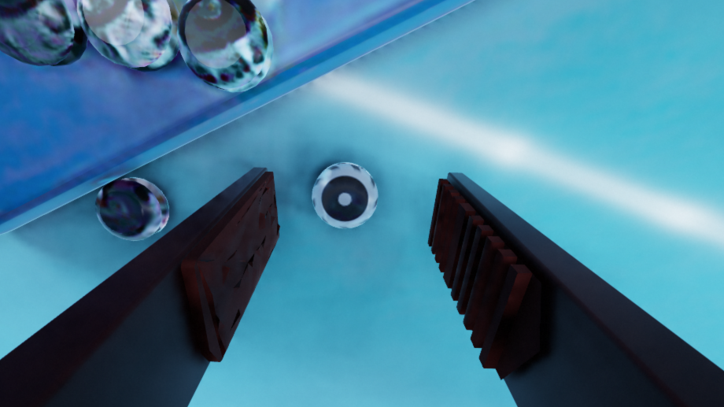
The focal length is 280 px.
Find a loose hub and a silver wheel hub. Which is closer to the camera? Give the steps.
Loose hub: pixel (222, 34), depth ≈ 6.6 cm
Silver wheel hub: pixel (337, 190), depth ≈ 9.2 cm
Comparison: 6.6 < 9.2
Answer: loose hub
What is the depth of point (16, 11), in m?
0.064
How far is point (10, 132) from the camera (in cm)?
8.6
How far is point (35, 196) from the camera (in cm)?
9.1
